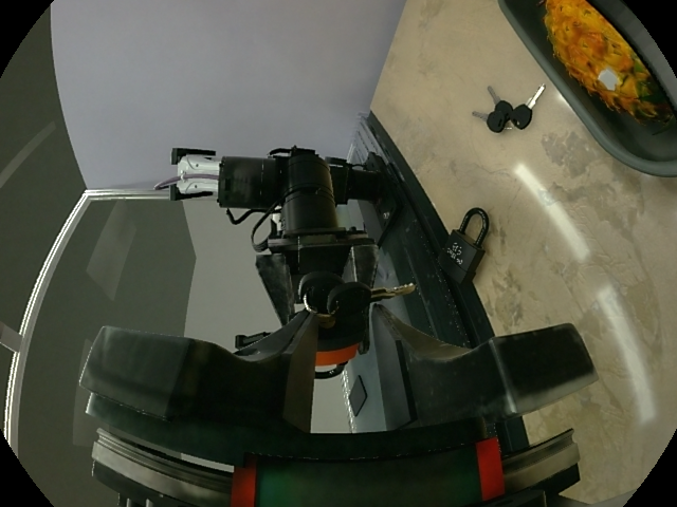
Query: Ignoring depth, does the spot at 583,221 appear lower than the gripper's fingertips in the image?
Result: No.
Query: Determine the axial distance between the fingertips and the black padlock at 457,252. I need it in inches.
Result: It's 5.0 inches.
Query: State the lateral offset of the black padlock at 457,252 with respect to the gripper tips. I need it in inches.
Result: 5.6 inches to the right, roughly.
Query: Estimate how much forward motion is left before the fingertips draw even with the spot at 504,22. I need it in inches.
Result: Close to 10.0 inches.
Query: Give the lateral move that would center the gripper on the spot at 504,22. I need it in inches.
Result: Maybe 8.3 inches to the right.
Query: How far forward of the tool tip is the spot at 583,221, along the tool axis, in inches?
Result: 1.8 inches.
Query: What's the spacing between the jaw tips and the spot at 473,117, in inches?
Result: About 12.1 inches.
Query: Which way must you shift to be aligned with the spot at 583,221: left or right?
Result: My answer: right.
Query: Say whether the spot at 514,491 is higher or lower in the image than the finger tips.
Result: In the image, the spot at 514,491 appears lower than the finger tips.
